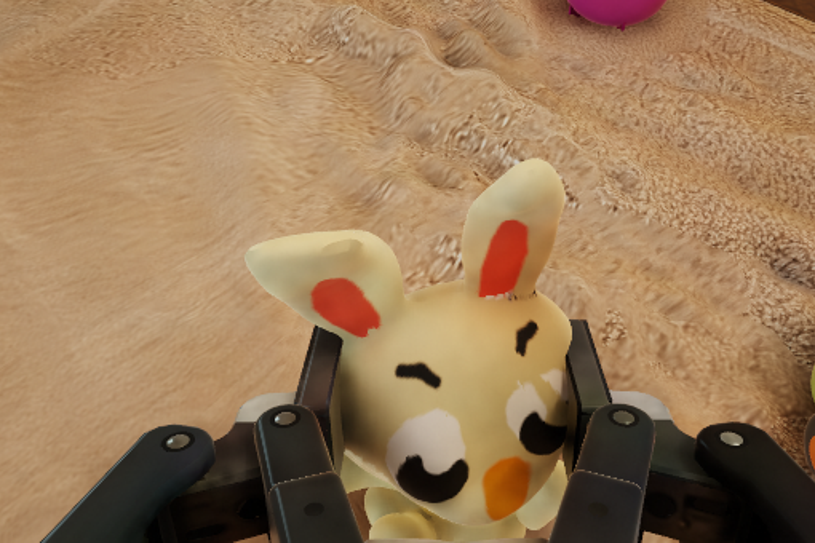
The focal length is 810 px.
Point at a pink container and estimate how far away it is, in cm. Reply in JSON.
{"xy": [627, 8], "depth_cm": 37.8}
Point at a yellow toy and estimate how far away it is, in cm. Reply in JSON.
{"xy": [473, 409], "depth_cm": 16.3}
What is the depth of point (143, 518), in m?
0.131
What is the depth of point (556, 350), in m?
0.173
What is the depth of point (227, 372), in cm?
26.4
